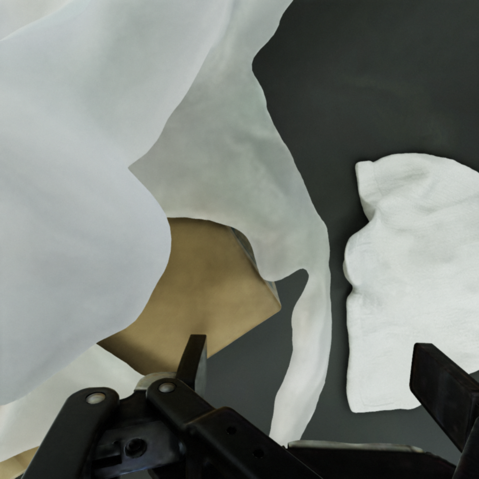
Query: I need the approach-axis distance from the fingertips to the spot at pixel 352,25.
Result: 26.9 centimeters in the pointing direction.
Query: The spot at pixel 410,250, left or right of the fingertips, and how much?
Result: Should be 16.1 centimeters right.
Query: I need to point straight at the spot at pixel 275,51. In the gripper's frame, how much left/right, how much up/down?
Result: You'd move 0.7 centimeters right and 20.6 centimeters up.
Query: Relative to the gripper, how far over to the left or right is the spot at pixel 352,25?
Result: About 8.9 centimeters right.
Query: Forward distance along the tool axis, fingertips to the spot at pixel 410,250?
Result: 25.0 centimeters along the approach axis.
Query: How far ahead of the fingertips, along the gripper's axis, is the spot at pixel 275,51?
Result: 26.9 centimeters ahead.
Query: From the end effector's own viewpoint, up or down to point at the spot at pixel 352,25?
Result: Should be up.
